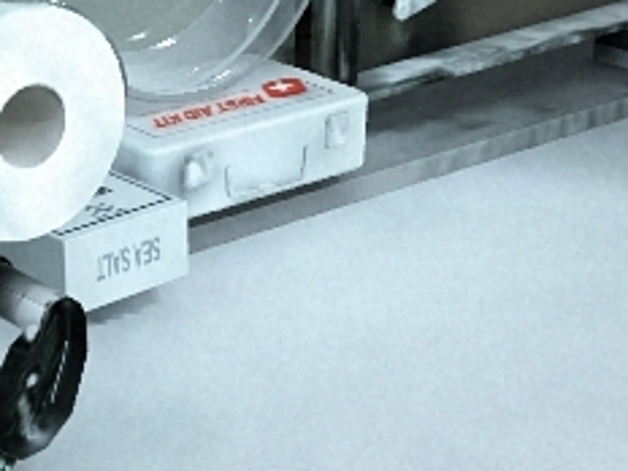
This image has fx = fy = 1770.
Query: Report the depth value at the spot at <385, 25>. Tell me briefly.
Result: Roughly 1.324 m from the viewpoint.
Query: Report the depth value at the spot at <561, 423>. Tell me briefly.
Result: Roughly 0.970 m from the viewpoint.
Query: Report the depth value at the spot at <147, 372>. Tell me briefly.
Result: Roughly 1.010 m from the viewpoint.
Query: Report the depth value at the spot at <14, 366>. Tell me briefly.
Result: Roughly 0.862 m from the viewpoint.
